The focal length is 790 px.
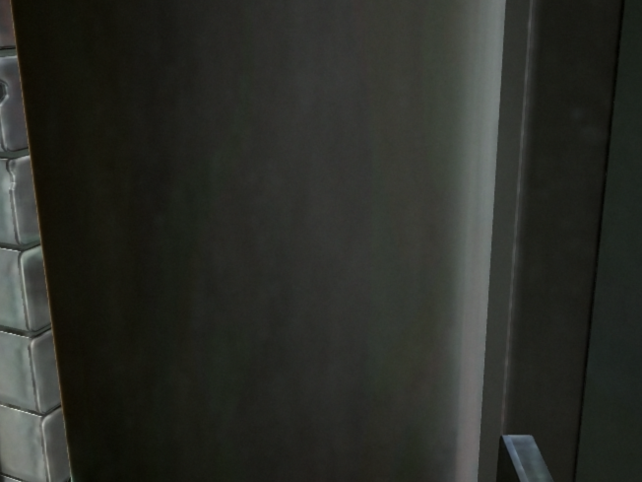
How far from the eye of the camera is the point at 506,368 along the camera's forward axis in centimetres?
46.9

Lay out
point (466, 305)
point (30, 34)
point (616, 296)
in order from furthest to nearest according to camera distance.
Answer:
point (616, 296), point (466, 305), point (30, 34)

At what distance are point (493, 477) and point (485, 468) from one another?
0.097 ft

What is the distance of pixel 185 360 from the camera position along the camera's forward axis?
0.131 m

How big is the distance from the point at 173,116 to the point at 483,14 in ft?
0.253

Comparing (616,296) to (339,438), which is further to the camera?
(616,296)

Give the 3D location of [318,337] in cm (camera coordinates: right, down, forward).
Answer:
(0.0, 1.7, 13.8)

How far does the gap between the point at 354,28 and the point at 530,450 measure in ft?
0.324

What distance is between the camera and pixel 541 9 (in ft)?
1.345

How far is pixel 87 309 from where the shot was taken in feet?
0.425

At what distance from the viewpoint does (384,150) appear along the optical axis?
0.136m

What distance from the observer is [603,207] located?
0.416 meters

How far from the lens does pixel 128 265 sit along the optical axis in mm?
126

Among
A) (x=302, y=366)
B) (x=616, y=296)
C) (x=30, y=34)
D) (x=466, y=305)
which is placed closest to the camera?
(x=30, y=34)

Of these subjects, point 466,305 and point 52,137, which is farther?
point 466,305

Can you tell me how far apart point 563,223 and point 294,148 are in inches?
13.30

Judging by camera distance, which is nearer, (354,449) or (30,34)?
(30,34)

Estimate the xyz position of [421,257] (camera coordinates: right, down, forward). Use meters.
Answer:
(0.019, 0.003, 0.150)

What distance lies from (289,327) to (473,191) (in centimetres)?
6.0

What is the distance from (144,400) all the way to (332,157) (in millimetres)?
52

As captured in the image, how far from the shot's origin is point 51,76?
118mm

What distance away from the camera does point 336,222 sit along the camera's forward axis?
0.133m

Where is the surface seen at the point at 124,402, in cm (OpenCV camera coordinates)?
(-3.3, 2.8, 13.4)
